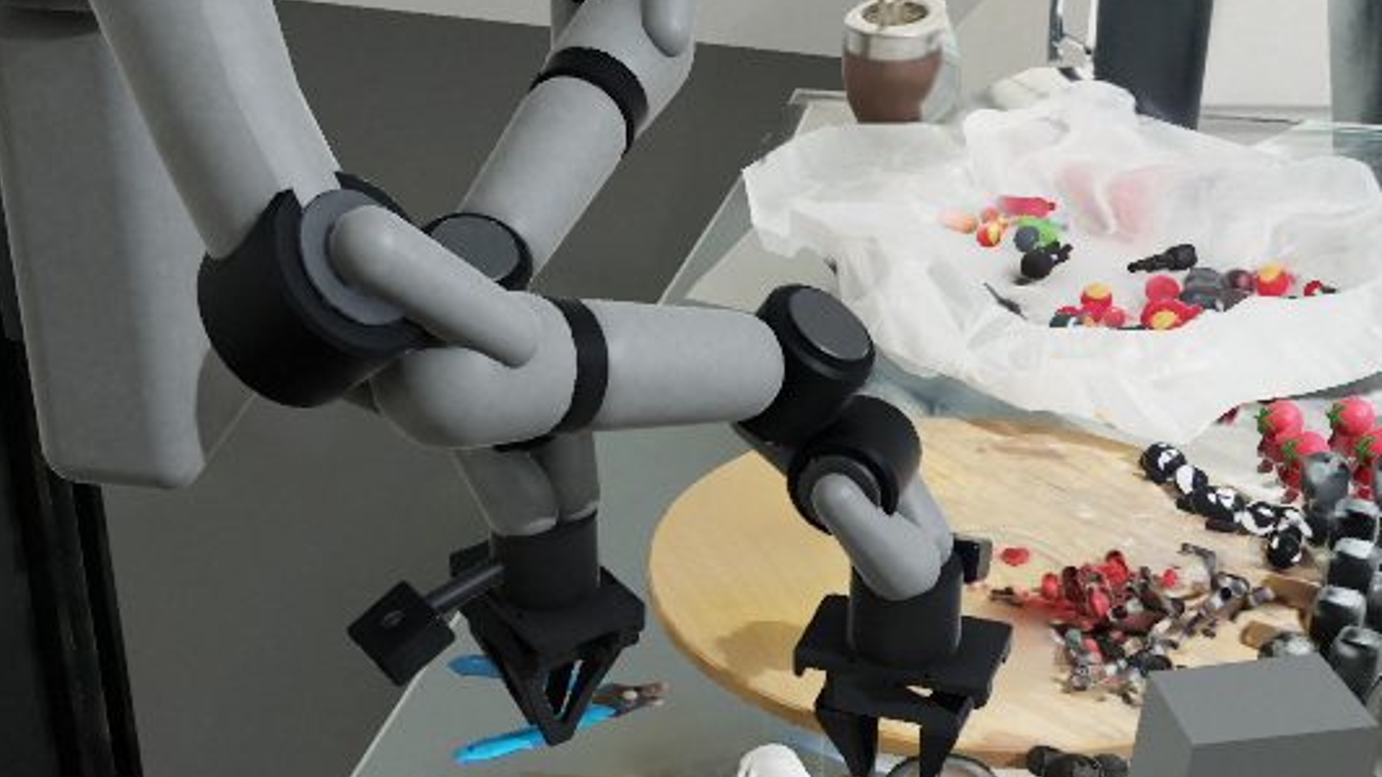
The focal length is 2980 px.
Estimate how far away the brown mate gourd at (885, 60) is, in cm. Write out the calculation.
True size ≈ 9.0 cm
Edge pixels: (841, 65), (960, 53)
Apparent size = sqrt((960 - 841)^2 + (65 - 53)^2) = 120 px
Depth = focal length * true size / apparent size = 2980 * 9.0 / 120 = 223.5 cm
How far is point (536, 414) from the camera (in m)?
1.331
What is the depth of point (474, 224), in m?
1.519
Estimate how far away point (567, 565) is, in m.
1.533
